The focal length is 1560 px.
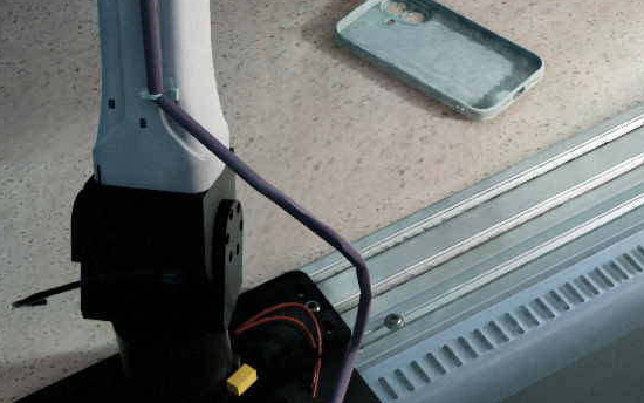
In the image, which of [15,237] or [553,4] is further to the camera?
[553,4]

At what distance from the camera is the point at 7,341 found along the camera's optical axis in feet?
3.155

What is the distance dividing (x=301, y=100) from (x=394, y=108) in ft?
0.218

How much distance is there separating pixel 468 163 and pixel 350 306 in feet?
0.459

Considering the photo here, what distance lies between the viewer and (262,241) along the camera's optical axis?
1.004 metres

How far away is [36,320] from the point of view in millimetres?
972

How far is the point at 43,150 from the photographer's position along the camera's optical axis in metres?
1.081

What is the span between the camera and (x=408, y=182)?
103.2cm

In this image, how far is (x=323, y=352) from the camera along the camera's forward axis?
0.917 m

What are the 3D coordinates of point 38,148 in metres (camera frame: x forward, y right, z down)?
(1.083, -0.196, -0.037)

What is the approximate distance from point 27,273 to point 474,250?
0.937 feet

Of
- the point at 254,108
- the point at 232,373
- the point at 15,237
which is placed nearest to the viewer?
the point at 232,373

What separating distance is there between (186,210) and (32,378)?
194mm

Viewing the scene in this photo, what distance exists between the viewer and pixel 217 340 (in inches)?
34.29

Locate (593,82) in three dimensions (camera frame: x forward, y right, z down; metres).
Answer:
(1.088, 0.190, -0.084)

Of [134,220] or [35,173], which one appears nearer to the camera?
[134,220]

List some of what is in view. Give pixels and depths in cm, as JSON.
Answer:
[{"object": "light blue phone case", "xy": [460, 54], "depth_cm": 111.6}]

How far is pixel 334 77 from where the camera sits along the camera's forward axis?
1112mm
